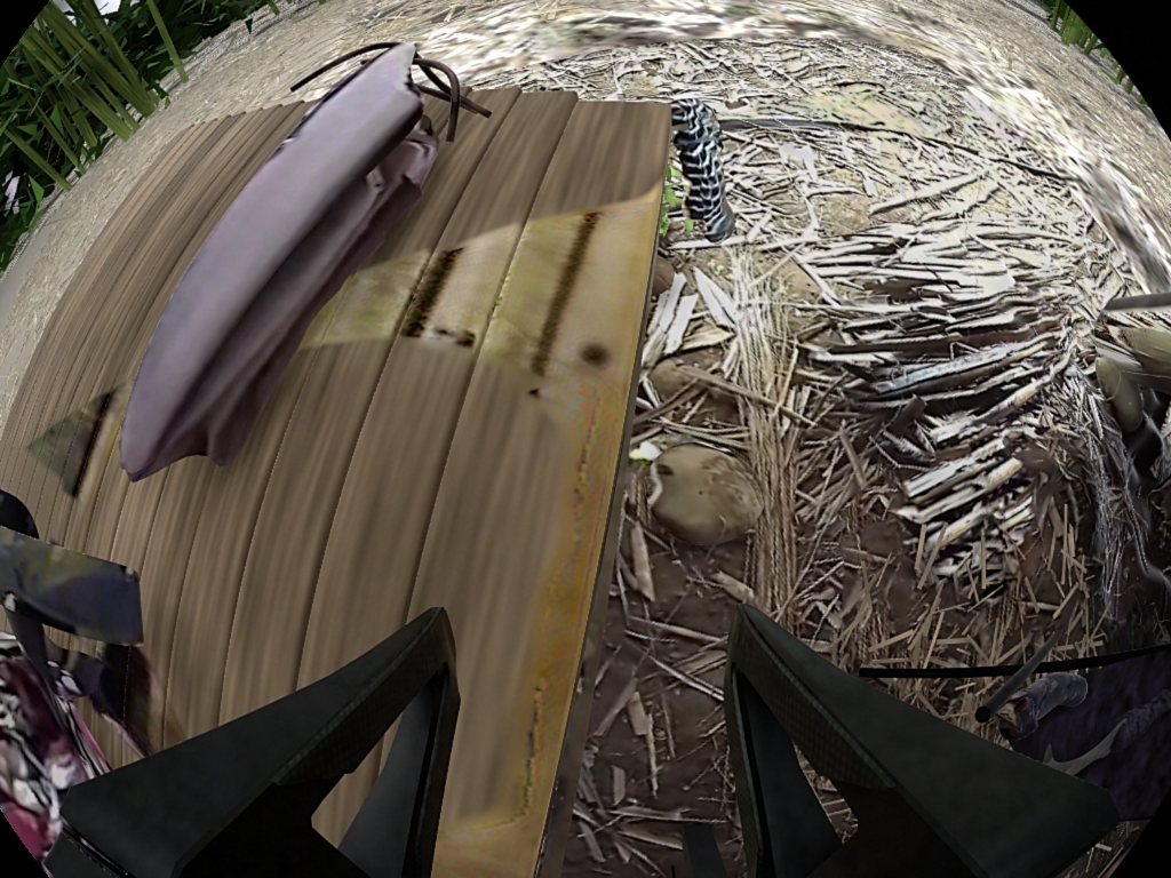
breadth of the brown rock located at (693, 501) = 17.7 centimetres
